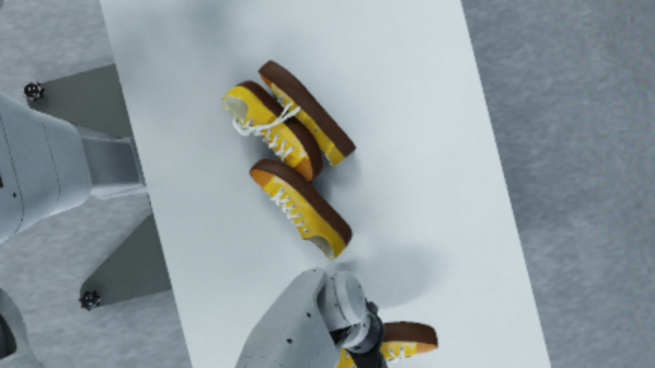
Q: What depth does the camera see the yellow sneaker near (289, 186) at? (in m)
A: 0.91 meters
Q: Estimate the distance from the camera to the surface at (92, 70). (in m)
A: 1.66 meters
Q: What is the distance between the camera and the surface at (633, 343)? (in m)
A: 1.78 meters
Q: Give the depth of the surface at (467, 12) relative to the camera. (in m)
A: 1.73 meters
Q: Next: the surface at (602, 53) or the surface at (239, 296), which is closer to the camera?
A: the surface at (239, 296)
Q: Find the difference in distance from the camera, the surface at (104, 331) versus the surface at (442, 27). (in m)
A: 0.77 meters
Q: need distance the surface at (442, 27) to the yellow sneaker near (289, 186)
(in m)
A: 0.45 meters
